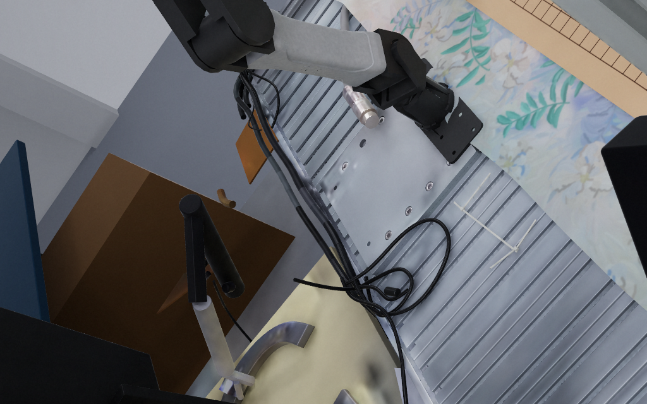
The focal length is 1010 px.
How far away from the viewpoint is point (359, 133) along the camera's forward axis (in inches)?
59.97

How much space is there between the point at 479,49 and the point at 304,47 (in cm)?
30.6

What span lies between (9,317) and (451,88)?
657mm

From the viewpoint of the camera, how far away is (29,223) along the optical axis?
8.445 feet

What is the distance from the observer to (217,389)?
5.534 feet

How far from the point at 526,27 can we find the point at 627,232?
366mm

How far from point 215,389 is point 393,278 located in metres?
0.477

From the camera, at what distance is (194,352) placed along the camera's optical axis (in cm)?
296.5

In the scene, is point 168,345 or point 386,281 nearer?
point 386,281

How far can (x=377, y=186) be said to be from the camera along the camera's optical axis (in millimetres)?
1444

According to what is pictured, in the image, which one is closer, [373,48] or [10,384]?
[10,384]

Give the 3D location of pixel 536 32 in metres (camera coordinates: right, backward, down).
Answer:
(0.280, -1.323, -0.223)

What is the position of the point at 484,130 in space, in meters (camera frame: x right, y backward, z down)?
(0.210, -1.315, -0.093)

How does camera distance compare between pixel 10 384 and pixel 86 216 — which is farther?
pixel 86 216

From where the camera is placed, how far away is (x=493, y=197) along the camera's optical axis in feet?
4.187

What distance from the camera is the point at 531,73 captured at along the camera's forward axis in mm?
1306

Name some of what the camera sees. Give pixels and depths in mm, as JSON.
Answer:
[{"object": "cable tie", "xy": [516, 249], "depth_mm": 1209}]

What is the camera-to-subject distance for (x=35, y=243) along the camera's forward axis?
2.520 meters
